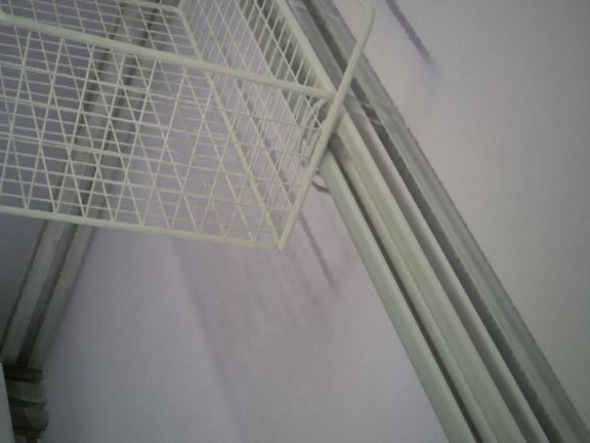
Which object has the greater depth, the white wire basket at (300, 199) or pixel (52, 282)?
Pixel (52, 282).
From the camera, how far is pixel (99, 252)?
About 111.3 cm.
Looking at this photo, what's the depth of pixel (94, 294)?
About 110.2 cm.
